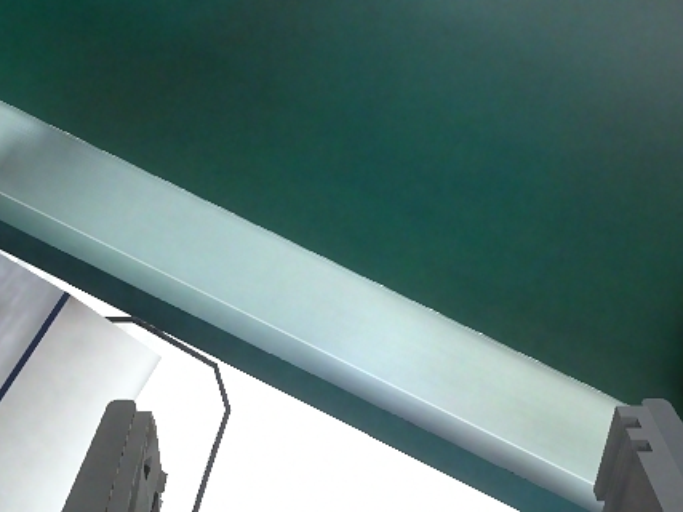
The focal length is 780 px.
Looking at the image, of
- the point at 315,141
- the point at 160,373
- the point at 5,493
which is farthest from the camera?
the point at 315,141

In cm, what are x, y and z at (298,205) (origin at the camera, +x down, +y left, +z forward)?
(-2.2, 1.9, 33.5)

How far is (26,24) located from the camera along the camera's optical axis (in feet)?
1.130

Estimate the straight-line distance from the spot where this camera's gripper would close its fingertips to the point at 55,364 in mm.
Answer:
115

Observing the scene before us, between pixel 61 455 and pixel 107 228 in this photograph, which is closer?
pixel 61 455

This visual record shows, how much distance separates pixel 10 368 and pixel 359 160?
0.200 meters

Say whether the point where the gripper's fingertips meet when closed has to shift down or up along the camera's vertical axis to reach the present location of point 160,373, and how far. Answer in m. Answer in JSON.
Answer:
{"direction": "down", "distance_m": 0.022}

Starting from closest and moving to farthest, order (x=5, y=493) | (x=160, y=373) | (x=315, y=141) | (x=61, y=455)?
1. (x=5, y=493)
2. (x=61, y=455)
3. (x=160, y=373)
4. (x=315, y=141)

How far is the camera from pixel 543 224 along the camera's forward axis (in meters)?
0.342

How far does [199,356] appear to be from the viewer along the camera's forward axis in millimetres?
309

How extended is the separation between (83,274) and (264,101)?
0.108 meters

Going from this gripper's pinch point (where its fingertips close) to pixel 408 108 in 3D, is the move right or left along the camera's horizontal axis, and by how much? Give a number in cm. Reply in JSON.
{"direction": "right", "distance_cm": 2.4}

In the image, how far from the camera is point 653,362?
0.332 metres

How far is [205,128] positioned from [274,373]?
4.36 inches

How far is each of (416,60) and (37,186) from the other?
0.175 m

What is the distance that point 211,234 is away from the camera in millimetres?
326

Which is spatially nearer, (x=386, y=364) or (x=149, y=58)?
(x=386, y=364)

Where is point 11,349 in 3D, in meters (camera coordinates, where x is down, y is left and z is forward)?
(0.021, 0.074, 0.172)

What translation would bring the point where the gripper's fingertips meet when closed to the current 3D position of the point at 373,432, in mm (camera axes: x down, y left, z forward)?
(46, -7, 213)

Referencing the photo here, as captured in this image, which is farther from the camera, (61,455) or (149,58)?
(149,58)

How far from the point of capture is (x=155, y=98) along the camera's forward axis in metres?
0.341

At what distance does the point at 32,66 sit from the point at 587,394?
0.276m

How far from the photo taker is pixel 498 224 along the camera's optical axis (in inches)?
13.40

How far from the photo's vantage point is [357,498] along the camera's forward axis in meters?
0.308

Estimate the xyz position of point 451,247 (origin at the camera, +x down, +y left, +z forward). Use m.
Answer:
(-0.004, -0.047, 0.336)

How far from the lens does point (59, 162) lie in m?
0.328

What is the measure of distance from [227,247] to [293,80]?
0.082 metres
